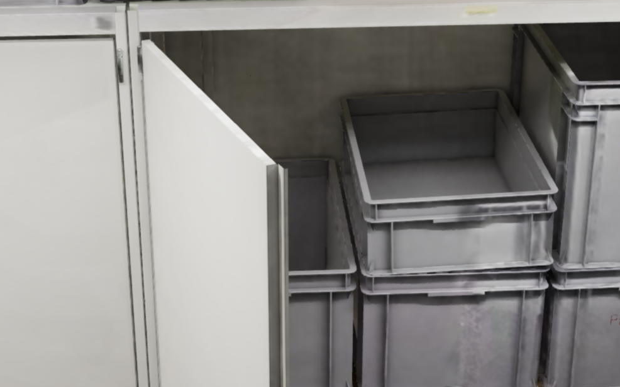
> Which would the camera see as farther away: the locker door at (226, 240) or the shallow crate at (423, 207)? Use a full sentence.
As for the locker door at (226, 240) and the shallow crate at (423, 207), the farther away is the shallow crate.
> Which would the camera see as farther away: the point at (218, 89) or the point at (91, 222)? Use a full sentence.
As for the point at (218, 89) and the point at (91, 222), the farther away is the point at (218, 89).
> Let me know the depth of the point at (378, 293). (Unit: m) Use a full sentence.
From the viewpoint of this photo, the point at (378, 293) is 2.82 meters away.
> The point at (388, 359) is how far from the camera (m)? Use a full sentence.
Along the camera's viewing axis, the point at (388, 359) is 2.91 meters out.
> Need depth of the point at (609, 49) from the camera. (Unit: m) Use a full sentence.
From where the picture was taken, the point at (609, 49) is about 3.23 meters away.
